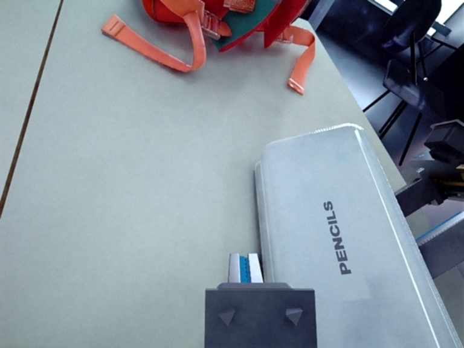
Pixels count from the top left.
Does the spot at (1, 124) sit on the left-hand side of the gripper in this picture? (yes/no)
Yes

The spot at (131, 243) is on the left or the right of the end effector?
Left

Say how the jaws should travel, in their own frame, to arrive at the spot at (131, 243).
Left 7.3 cm; up 1.0 cm; forward 1.5 cm

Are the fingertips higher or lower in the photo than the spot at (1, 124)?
Lower

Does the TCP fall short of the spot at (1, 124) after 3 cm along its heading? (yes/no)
Yes

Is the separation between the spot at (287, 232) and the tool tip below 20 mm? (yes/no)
No

